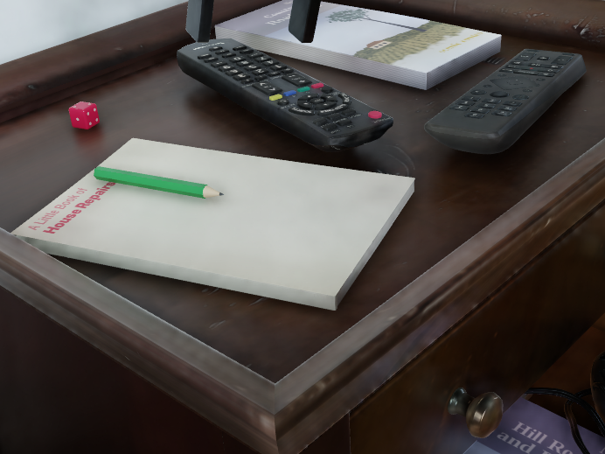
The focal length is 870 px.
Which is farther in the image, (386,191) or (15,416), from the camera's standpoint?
(15,416)

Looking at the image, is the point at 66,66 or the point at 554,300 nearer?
the point at 554,300

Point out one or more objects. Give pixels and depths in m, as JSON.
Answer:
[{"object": "black remote", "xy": [315, 111], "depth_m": 0.538}, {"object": "lavender book", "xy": [445, 47], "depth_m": 0.656}, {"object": "white book", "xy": [275, 223], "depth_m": 0.452}, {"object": "green writing utensil", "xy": [185, 189], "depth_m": 0.480}]

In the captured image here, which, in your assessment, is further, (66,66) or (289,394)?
(66,66)

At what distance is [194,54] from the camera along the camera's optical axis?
25.27 inches

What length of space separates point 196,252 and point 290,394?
14.2 centimetres

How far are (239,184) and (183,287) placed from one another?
0.09 metres

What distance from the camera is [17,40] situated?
0.69 metres

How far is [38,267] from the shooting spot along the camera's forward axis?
39.2 cm

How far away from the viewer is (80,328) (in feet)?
1.27

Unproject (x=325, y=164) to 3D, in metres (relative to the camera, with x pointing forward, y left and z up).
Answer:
(0.530, -0.014, 0.037)

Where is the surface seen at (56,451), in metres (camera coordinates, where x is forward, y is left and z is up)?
(0.563, 0.164, -0.149)

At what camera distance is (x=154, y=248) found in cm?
43.6

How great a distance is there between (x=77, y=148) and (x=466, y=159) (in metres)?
0.25

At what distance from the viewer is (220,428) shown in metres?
0.36

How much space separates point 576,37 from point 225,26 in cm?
28.3

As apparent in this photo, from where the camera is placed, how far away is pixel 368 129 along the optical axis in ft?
1.69

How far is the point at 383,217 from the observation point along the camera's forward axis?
1.479 feet
